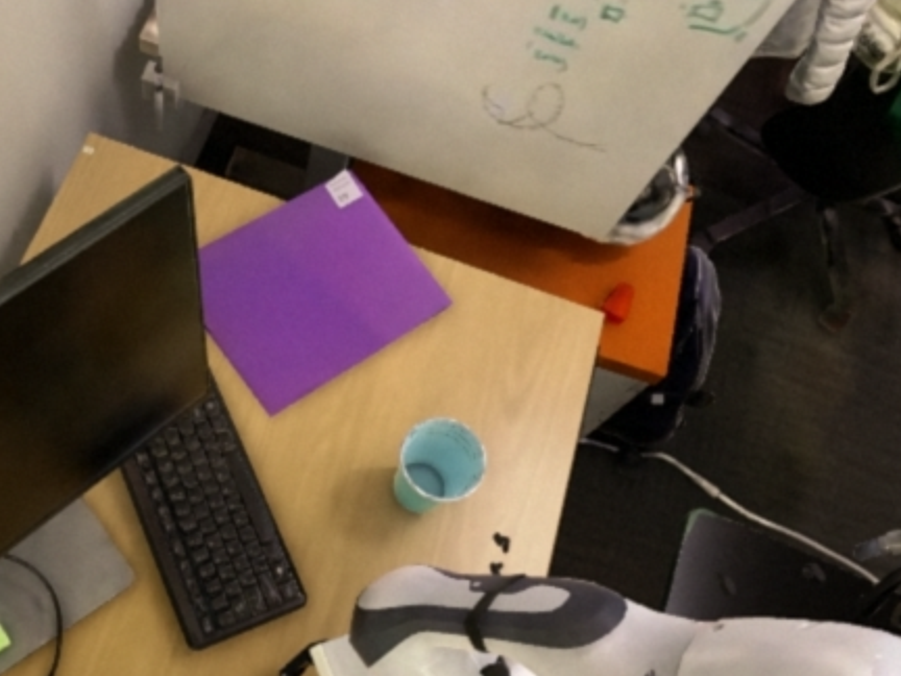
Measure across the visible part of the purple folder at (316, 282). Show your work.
Physical size: about 28.7 cm
Endpoints: (217, 344), (398, 232)
Apparent size = sqrt((398 - 217)^2 + (344 - 232)^2) = 213 px
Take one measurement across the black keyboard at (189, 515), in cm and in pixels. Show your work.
Physical size: about 14.2 cm
Endpoints: (144, 535), (260, 486)
Apparent size = sqrt((260 - 144)^2 + (535 - 486)^2) = 126 px
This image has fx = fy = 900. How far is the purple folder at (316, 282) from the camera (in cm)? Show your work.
Depth = focal length * physical size / apparent size = 900 * 28.7 / 213 = 121.3 cm
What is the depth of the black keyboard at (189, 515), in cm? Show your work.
Depth = focal length * physical size / apparent size = 900 * 14.2 / 126 = 101.4 cm
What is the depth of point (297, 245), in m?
1.16
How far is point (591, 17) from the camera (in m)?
1.02
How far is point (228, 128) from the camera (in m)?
2.12
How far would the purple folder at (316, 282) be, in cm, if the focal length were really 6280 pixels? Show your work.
Depth = focal length * physical size / apparent size = 6280 * 28.7 / 213 = 846.2 cm
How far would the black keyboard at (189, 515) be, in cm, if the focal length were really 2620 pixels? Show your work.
Depth = focal length * physical size / apparent size = 2620 * 14.2 / 126 = 295.3 cm
